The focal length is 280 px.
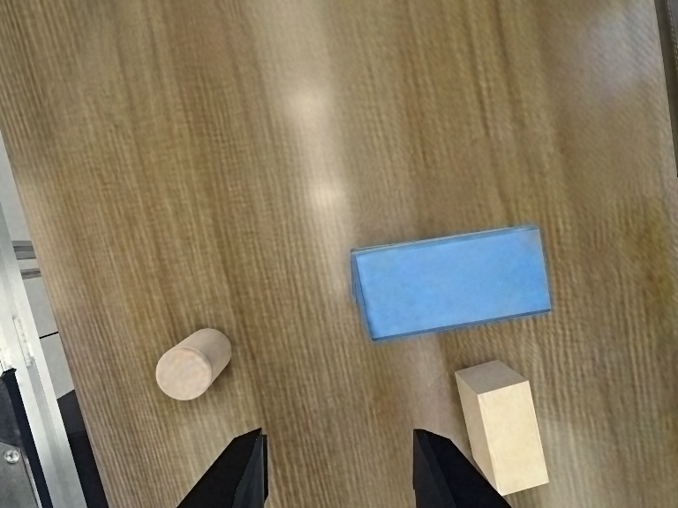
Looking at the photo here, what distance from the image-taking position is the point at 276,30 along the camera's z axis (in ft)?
0.55

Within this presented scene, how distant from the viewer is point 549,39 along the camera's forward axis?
173 millimetres

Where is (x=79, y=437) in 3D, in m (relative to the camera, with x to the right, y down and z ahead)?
(-0.393, 0.279, 0.427)

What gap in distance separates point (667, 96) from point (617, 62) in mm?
40

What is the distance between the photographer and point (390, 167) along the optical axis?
0.17 metres

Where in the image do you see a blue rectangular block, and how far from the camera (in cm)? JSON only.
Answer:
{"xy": [423, 282], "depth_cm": 8.8}

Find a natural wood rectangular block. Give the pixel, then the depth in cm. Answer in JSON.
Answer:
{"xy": [508, 466], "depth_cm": 15.7}

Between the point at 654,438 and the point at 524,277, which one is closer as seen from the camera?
the point at 524,277

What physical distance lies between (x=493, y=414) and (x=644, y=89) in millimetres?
221

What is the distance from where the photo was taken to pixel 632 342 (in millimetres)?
186

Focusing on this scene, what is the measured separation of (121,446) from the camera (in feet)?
0.59

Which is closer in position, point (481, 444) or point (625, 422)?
point (481, 444)

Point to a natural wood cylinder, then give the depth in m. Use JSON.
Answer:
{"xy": [196, 354], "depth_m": 0.146}

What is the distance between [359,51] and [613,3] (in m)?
0.16

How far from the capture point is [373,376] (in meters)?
0.18

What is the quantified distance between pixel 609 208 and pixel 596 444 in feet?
0.52

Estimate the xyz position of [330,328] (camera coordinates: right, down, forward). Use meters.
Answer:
(-0.005, 0.047, 0.179)

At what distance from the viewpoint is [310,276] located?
17.7 cm

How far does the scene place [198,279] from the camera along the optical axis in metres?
0.17

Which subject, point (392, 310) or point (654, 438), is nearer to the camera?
point (392, 310)
